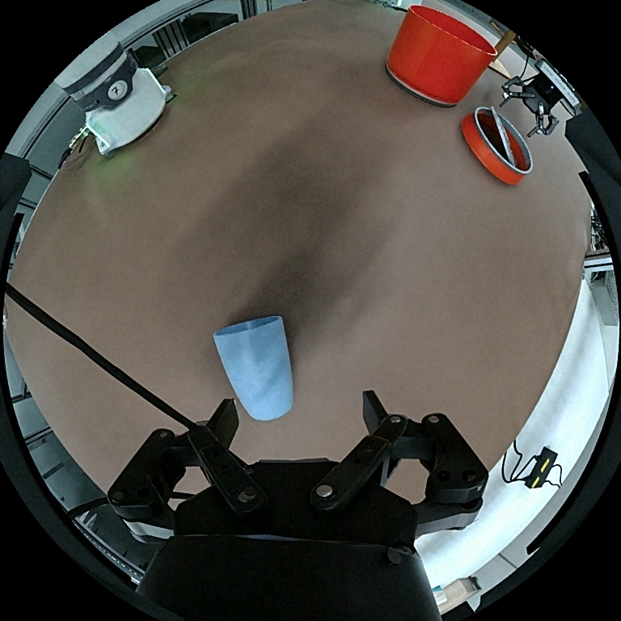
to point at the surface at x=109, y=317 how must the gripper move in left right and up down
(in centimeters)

31.4 cm left and 4.1 cm up

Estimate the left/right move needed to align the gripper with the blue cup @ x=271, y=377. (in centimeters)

3.2 cm left

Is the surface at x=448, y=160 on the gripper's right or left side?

right

